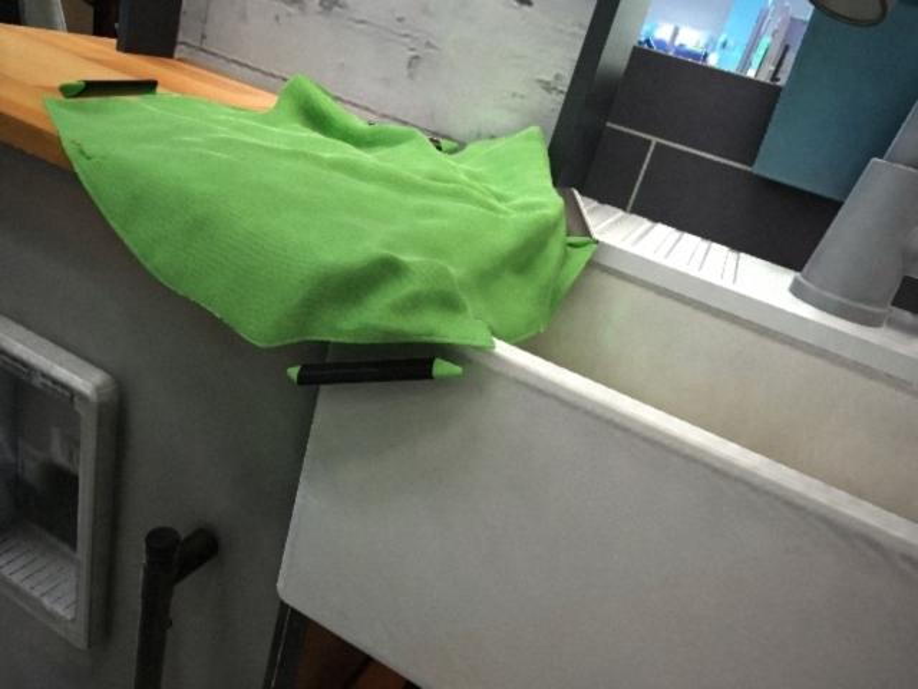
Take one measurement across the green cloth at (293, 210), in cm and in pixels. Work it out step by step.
Actual size ≈ 22.2 cm
Opposite edges: (100, 209), (586, 212)
Size in pixels = √((586 - 100)² + (212 - 209)²) = 486 px
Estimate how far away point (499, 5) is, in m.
0.413
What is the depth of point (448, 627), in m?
0.245
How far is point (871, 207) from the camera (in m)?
0.319
